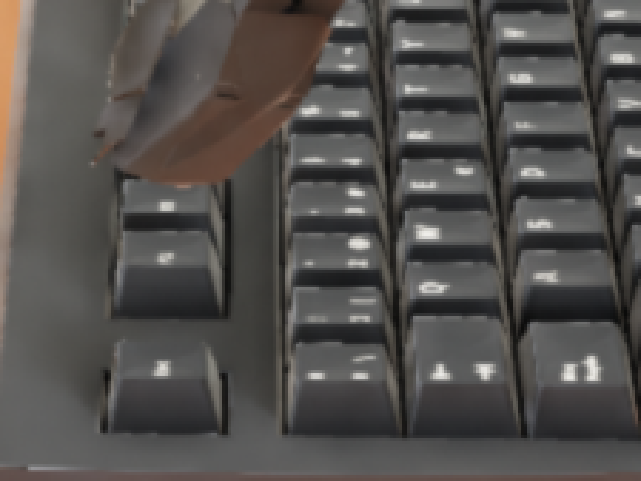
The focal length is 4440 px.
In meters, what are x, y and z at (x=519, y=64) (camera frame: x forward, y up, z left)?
(0.807, 0.032, -0.036)

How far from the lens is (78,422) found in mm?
702

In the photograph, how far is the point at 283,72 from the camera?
24.51 inches

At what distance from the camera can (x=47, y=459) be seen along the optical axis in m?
0.692

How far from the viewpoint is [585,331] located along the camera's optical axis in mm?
717

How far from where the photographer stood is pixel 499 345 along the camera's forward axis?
0.712 meters

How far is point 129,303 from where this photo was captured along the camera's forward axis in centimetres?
73.5

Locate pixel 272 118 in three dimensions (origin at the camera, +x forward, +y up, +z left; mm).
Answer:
(629, 17, 7)

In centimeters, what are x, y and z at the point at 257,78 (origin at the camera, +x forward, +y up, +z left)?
(62.0, 2.3, 0.9)

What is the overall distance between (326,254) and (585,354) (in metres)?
0.053

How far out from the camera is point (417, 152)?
0.777 meters

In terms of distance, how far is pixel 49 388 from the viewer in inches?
28.02

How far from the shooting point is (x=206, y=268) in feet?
2.408
